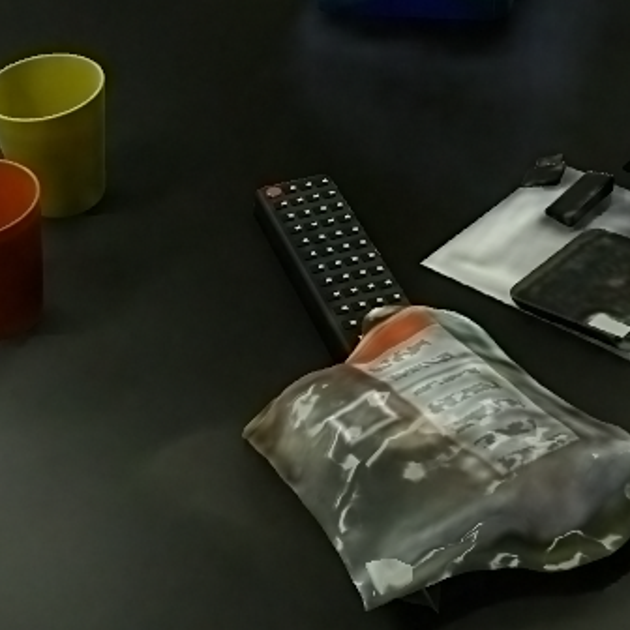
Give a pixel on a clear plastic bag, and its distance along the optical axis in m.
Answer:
[392,494], 0.848 m

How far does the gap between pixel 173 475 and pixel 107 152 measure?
331mm

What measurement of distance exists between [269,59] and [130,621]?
1.772ft

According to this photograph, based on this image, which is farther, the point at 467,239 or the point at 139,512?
the point at 467,239

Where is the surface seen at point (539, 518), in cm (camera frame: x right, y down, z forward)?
(10.8, 9.8, 84.6)

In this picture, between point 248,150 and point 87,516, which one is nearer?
point 87,516

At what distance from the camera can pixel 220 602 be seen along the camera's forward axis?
0.849 metres

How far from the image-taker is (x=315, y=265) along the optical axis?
1.034m

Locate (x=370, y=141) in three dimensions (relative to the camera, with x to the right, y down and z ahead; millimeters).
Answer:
(36, -115, 1167)

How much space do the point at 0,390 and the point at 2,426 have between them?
3.2cm

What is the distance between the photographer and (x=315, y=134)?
1.180 m

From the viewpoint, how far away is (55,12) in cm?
135.0

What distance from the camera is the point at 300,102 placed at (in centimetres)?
121.4

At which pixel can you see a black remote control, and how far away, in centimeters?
(315, 207), 108.3 centimeters

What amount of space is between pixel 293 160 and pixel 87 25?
26.2 cm

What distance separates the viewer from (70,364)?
1005 millimetres

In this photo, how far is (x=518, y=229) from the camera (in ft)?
3.515

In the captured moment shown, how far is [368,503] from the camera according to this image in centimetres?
84.5

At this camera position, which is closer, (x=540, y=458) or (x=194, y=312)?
(x=540, y=458)
